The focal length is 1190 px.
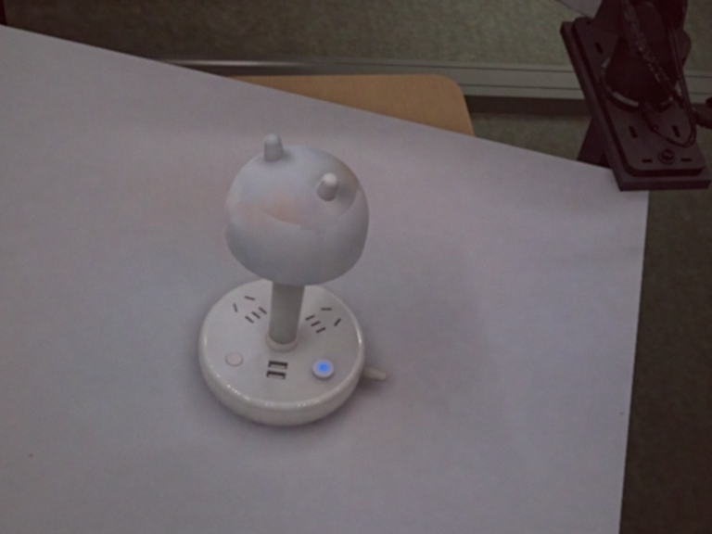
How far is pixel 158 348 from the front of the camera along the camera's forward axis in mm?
856

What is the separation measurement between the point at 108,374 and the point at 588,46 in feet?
1.780

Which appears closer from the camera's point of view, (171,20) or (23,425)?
(23,425)

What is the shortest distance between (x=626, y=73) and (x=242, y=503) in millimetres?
506

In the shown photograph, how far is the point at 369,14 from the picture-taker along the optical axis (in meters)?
2.060

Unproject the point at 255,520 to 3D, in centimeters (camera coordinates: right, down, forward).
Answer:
(-6.6, 16.6, 77.9)

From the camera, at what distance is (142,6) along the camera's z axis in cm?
200.7

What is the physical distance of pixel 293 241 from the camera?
705 millimetres

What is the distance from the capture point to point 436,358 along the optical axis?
879 mm

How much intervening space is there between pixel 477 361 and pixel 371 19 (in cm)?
127.2

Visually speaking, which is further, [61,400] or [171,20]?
[171,20]

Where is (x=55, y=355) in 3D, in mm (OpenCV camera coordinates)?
(-213, 63, 843)

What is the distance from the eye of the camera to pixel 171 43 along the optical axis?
195.6cm

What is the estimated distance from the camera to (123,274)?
2.934 feet

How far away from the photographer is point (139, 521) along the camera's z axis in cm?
77.0

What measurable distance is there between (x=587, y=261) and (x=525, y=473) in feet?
0.684

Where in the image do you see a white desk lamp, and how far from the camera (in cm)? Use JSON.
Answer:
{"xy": [289, 346], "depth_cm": 83.2}

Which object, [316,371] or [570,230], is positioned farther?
[570,230]
